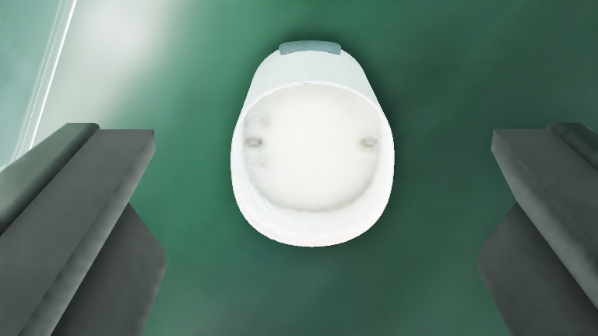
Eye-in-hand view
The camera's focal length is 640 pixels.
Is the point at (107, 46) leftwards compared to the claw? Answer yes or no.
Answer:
yes
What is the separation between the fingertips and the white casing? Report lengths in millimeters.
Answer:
30mm
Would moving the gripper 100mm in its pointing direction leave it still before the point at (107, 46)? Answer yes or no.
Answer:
no
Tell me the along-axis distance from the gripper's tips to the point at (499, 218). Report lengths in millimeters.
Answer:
51mm
